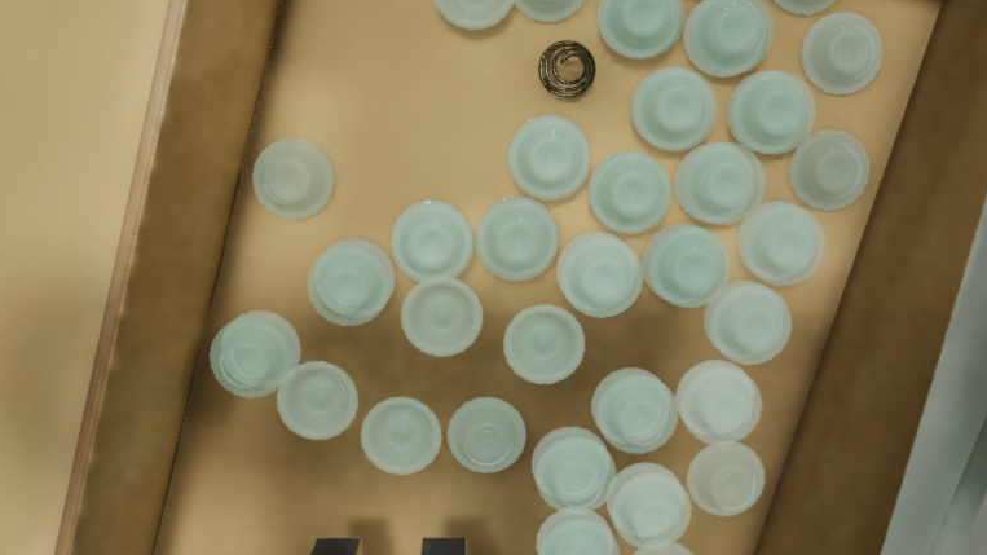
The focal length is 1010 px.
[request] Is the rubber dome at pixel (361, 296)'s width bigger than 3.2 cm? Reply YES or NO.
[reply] NO
